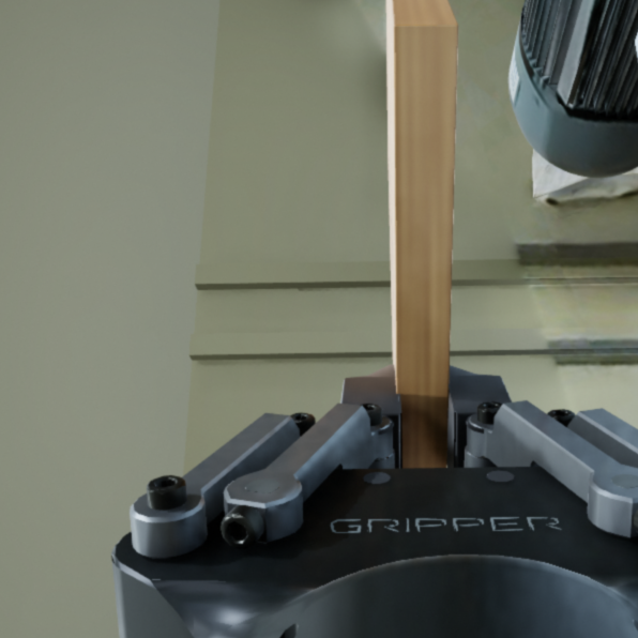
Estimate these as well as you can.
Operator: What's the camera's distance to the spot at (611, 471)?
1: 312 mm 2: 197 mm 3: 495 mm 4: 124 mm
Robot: 4: 124 mm
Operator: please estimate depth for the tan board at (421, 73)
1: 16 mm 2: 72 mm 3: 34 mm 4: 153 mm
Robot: 4: 153 mm
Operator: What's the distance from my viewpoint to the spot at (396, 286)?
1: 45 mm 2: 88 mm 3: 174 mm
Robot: 3: 174 mm
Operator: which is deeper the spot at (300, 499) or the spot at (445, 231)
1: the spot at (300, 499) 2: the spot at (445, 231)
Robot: 2: the spot at (445, 231)
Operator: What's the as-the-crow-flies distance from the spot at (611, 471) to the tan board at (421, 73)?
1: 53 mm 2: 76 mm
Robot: 2: 76 mm
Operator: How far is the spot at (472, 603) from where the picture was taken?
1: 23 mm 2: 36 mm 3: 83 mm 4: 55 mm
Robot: 3: 83 mm
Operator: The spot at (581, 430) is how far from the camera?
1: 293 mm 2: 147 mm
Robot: 2: 147 mm
